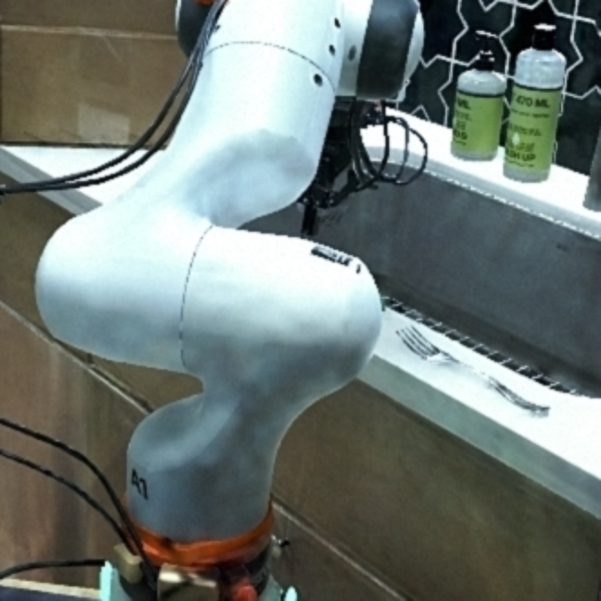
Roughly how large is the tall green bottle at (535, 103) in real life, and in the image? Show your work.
Physical size ≈ 17.9 cm
Edge pixels: (524, 182), (543, 51)
Size in the image = √((543 - 524)² + (182 - 51)²) = 132 px
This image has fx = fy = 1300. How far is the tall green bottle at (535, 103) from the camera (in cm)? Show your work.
Depth = focal length · physical size / size in the image = 1300 · 17.9 / 132 = 176.3 cm
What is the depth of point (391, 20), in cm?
109.0
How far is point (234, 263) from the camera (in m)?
0.892
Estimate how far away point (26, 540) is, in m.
2.105
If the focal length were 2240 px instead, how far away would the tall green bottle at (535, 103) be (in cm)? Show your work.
Depth = focal length · physical size / size in the image = 2240 · 17.9 / 132 = 303.8 cm
